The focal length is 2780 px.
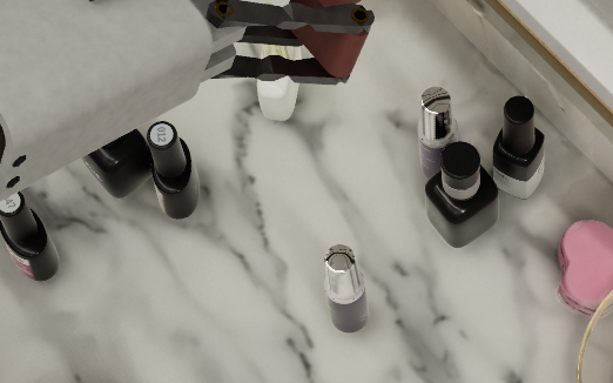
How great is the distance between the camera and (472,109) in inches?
56.83

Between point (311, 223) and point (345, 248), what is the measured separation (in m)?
0.10

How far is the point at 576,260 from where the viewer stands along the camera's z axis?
4.555ft

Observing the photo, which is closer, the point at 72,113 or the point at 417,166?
the point at 72,113

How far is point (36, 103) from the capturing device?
32.68 inches

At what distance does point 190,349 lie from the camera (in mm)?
1408

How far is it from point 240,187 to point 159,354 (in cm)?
9.8

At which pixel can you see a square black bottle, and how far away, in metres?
(458, 215), 1.379 metres

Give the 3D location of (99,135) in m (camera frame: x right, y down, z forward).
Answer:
(-0.064, -0.017, 0.862)

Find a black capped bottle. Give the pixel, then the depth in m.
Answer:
(173, 194), 1.402 m

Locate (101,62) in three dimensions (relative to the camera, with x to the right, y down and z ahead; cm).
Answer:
(-6.2, -3.9, 84.5)

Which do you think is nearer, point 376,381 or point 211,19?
point 211,19

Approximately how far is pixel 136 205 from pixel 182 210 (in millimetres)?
29

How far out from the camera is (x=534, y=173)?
1.40 meters

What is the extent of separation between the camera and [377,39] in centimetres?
146.1

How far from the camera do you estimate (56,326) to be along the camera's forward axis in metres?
1.42

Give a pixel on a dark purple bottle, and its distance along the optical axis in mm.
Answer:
(355,311), 1375 mm

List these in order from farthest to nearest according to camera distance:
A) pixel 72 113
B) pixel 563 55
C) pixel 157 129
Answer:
pixel 157 129 > pixel 563 55 > pixel 72 113

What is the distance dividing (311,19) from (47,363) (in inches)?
22.03

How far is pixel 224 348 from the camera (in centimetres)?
140.7
